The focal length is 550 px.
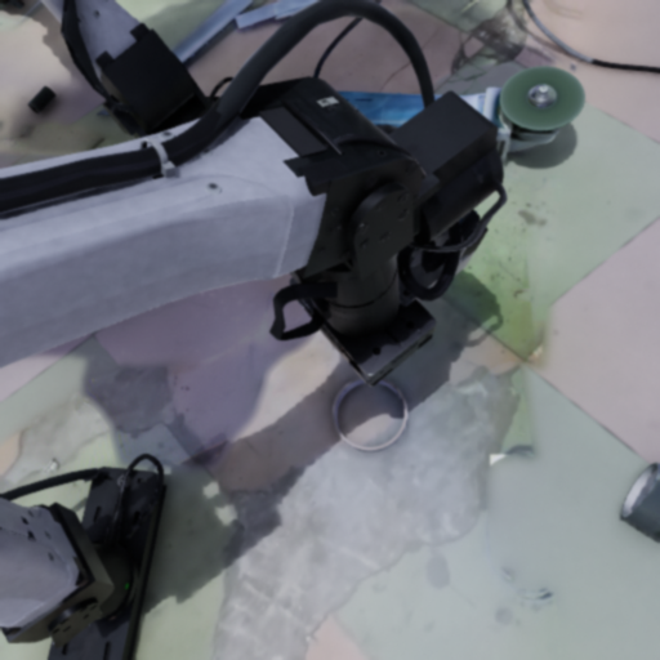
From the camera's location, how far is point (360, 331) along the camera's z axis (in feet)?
1.28

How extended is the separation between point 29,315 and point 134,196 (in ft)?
0.17

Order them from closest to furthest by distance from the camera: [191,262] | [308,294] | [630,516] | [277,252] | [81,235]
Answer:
[81,235] → [191,262] → [277,252] → [308,294] → [630,516]

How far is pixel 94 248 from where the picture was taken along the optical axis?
0.17 meters

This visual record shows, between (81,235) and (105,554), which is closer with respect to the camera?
(81,235)

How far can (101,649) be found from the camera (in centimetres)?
48.6

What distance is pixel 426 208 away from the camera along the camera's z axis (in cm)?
31.4

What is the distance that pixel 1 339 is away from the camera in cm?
17.6

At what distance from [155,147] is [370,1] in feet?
0.61

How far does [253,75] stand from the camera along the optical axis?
222mm

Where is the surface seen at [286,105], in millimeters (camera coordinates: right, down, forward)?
(-19, -97, 238)

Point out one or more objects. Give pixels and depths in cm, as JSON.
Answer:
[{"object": "curved blue-grey strip", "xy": [194, 39], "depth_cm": 77.0}, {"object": "tape roll", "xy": [387, 446], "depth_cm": 52.5}, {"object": "power cord", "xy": [536, 22], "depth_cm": 65.8}]

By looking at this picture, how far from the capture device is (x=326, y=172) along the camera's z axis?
216mm

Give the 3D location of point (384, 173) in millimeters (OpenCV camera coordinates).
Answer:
(23, -66, 235)

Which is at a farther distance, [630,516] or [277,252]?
[630,516]

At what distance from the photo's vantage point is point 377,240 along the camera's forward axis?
0.858 ft

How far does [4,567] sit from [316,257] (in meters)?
0.24

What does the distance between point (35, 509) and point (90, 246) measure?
0.28 meters
